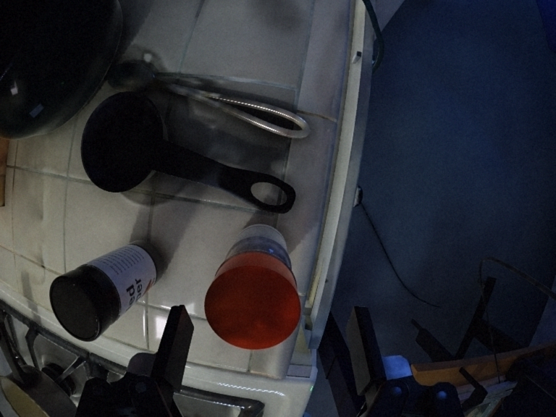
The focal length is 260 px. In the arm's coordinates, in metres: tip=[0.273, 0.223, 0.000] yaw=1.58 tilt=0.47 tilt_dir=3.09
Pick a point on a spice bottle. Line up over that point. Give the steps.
Spice bottle: at (114, 271)
Spot straight below the gripper: (269, 281)
Offset right in the picture ≈ -0.103 m
Offset up in the picture ≈ 0.004 m
Picture right, in the arm's axes = (cos(yaw), sin(yaw)) = (cos(1.58), sin(1.58)) = (-0.009, 1.000)
Picture up, in the arm's axes = (-sin(yaw), cos(yaw)) = (-1.000, -0.009)
Move = offset right * picture right + offset up * picture up = -0.103 * (-0.009, 1.000) + 0.004 * (-1.000, -0.009) = (-0.003, -0.103) m
Target = tip + move = (0.273, 0.223) + (-0.003, -0.103) = (0.270, 0.120) m
Length of the move = sqrt((-0.003)^2 + (-0.103)^2) = 0.103 m
Lined up to begin with (within 0.02 m)? 0.103 >= 0.02, so no
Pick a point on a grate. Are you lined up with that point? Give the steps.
Grate: at (33, 329)
Spot straight below the gripper: (269, 281)
Offset right in the picture ≈ -0.343 m
Offset up in the picture ≈ -0.135 m
Picture right, in the arm's axes = (cos(yaw), sin(yaw)) = (cos(1.58), sin(1.58)) = (-0.009, 1.000)
Picture up, in the arm's axes = (-sin(yaw), cos(yaw)) = (-1.000, -0.009)
Move = offset right * picture right + offset up * picture up = -0.343 * (-0.009, 1.000) + (-0.135) * (-1.000, -0.009) = (0.138, -0.342) m
Target = tip + move = (0.273, 0.223) + (0.138, -0.342) = (0.411, -0.119) m
Length of the move = sqrt(0.138^2 + (-0.342)^2) = 0.369 m
Lined up (within 0.02 m)? 0.369 >= 0.02, so no
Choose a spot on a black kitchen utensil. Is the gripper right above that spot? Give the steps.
Black kitchen utensil: at (118, 137)
Spot straight below the gripper: (269, 281)
Offset right in the picture ≈ -0.142 m
Offset up in the picture ≈ 0.105 m
Picture right, in the arm's axes = (cos(yaw), sin(yaw)) = (cos(1.58), sin(1.58)) = (-0.009, 1.000)
Picture up, in the arm's axes = (-sin(yaw), cos(yaw)) = (-1.000, -0.009)
Move = offset right * picture right + offset up * picture up = -0.142 * (-0.009, 1.000) + 0.105 * (-1.000, -0.009) = (-0.104, -0.143) m
Target = tip + move = (0.273, 0.223) + (-0.104, -0.143) = (0.169, 0.080) m
Length of the move = sqrt((-0.104)^2 + (-0.143)^2) = 0.177 m
Lined up (within 0.02 m)? 0.177 >= 0.02, so no
